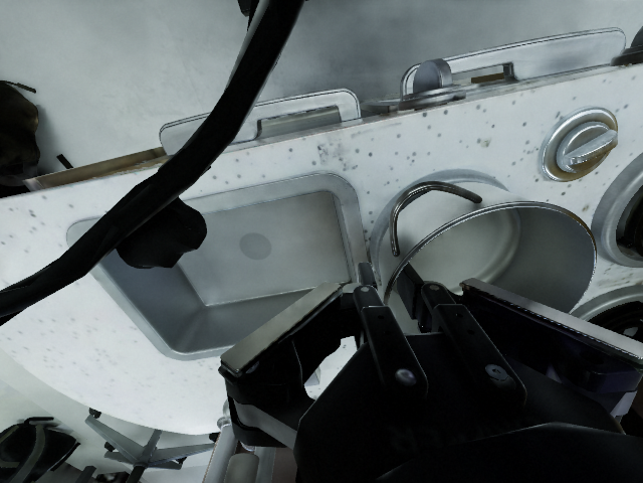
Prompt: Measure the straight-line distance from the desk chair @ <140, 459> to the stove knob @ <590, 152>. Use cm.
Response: 197.7

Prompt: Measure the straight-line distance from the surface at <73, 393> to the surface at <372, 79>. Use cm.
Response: 81.6

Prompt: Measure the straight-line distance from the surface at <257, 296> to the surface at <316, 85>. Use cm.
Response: 57.4

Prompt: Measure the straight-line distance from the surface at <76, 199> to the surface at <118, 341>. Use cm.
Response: 17.0

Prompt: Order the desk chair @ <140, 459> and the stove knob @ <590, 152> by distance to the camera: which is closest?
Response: stove knob

